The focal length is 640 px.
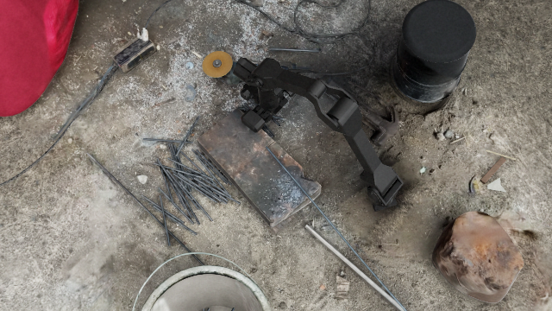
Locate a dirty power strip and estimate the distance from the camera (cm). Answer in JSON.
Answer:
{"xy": [141, 52], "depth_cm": 195.3}

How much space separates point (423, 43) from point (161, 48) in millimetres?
820

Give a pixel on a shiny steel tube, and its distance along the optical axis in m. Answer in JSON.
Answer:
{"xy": [364, 276], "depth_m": 1.711}

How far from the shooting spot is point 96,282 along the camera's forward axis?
1.738 metres

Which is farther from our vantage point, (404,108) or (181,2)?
(181,2)

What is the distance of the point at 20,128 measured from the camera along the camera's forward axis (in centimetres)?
191.2

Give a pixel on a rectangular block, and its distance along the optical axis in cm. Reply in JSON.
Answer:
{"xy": [224, 142], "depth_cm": 181.6}

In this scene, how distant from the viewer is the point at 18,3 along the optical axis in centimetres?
176.8

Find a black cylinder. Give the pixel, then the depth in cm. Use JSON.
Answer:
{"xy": [450, 34], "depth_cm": 169.9}

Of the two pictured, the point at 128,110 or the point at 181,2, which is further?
the point at 181,2

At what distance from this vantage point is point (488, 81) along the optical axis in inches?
76.87

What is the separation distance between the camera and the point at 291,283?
172.3 cm

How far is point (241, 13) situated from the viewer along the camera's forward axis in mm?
2042

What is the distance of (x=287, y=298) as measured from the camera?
5.599 feet

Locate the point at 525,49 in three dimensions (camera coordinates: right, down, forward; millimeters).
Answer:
(779, -330, 1986)

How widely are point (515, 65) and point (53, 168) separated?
1.430 m

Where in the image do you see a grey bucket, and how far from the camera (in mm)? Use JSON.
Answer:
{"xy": [182, 284], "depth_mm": 1518}

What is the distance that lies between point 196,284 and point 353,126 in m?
0.542

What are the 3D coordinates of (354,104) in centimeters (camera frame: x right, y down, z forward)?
(18.7, -12.3, 152.3)

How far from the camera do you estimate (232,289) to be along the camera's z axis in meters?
1.571

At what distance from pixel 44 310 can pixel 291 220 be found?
2.329 ft

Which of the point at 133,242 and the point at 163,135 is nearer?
the point at 133,242
